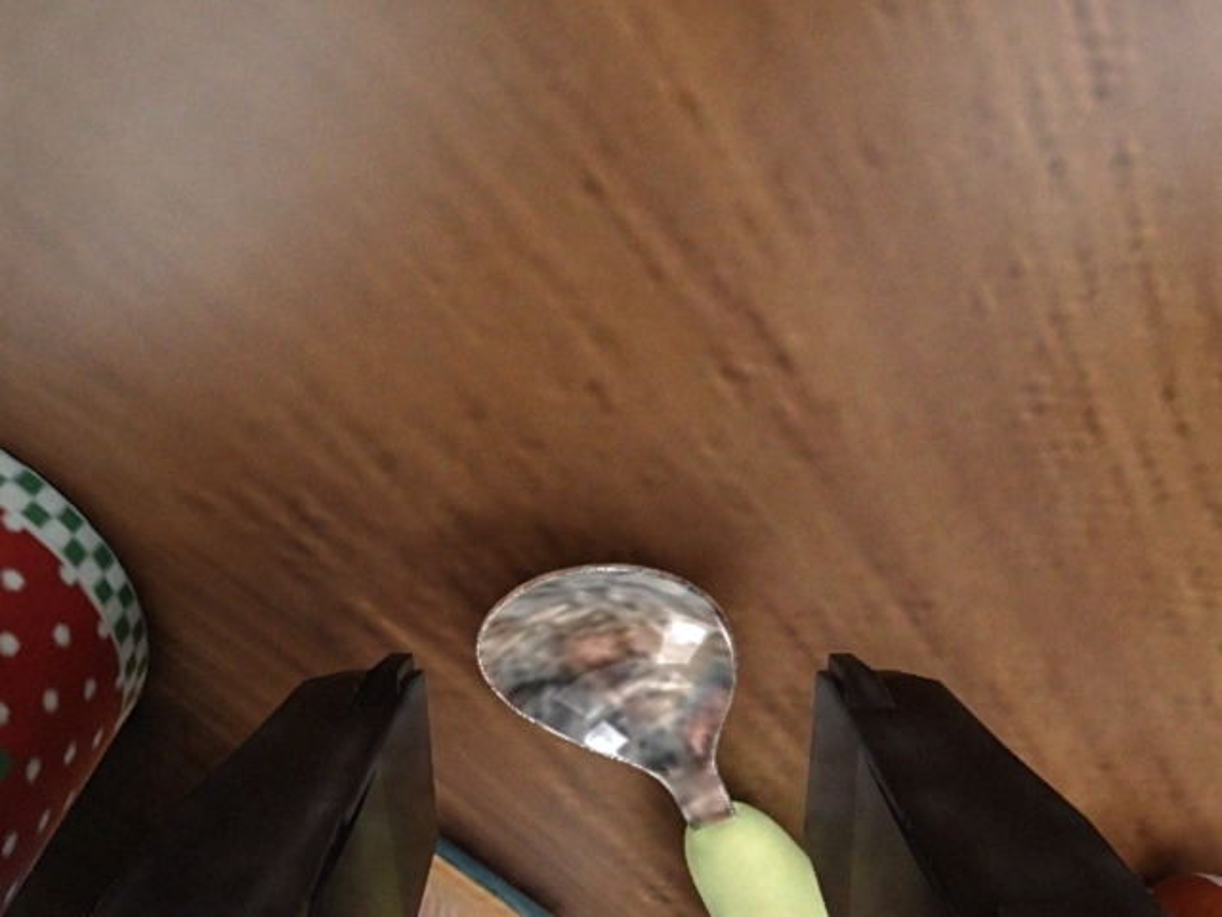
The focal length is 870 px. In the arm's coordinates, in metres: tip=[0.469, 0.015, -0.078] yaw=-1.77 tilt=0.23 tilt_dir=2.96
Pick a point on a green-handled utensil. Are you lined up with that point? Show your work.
Green-handled utensil: at (592, 681)
Going straight down, the gripper lands at: (619, 645)
Gap right in the image ≈ -0.003 m
Gap up in the image ≈ -0.006 m
Image right, in the arm's axes = (cos(yaw), sin(yaw)) = (cos(-1.77), sin(-1.77)) = (-0.198, -0.980)
Image up, in the arm's axes = (-sin(yaw), cos(yaw)) = (0.980, -0.198)
Move = gap right × image right + gap up × image up = -0.003 × (-0.198, -0.980) + (-0.006) × (0.980, -0.198) = (-0.005, 0.004) m
Goal = tip + move = (0.469, 0.015) + (-0.005, 0.004) = (0.464, 0.019) m
Distance to move = √((-0.005)² + 0.004²) = 0.006 m
Lined up (within 0.02 m)? 0.006 < 0.02, so yes
